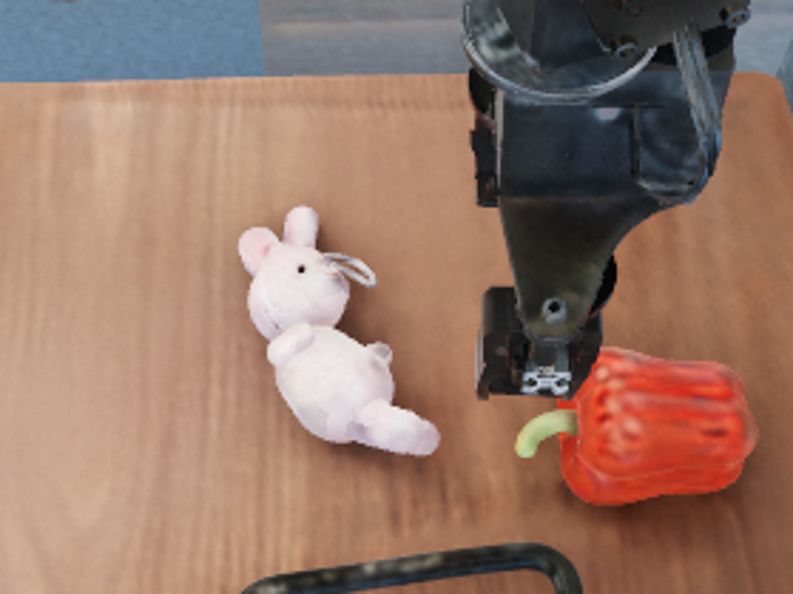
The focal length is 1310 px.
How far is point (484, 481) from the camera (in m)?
0.441
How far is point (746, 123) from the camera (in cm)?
53.2
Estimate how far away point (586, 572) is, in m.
0.426
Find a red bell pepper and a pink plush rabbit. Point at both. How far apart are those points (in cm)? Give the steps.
Red bell pepper: at (672, 424), depth ≈ 41.0 cm
Pink plush rabbit: at (316, 382), depth ≈ 42.5 cm
Gap across the image ≈ 11.4 cm
Depth gap = 42.5 - 41.0 = 1.5 cm
Total distance = sqrt(gap across the image^2 + depth gap^2) = sqrt(11.4^2 + 1.5^2) = 11.5 cm
